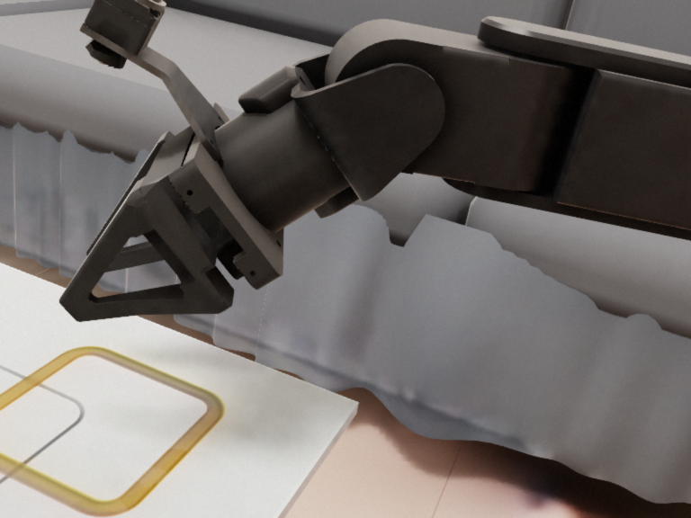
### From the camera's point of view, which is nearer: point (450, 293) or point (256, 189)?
point (256, 189)

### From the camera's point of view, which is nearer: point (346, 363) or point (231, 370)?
point (231, 370)

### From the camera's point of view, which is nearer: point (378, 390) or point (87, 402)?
point (87, 402)

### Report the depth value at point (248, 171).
roughly 326 millimeters

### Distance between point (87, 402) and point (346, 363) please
roughly 614 millimeters

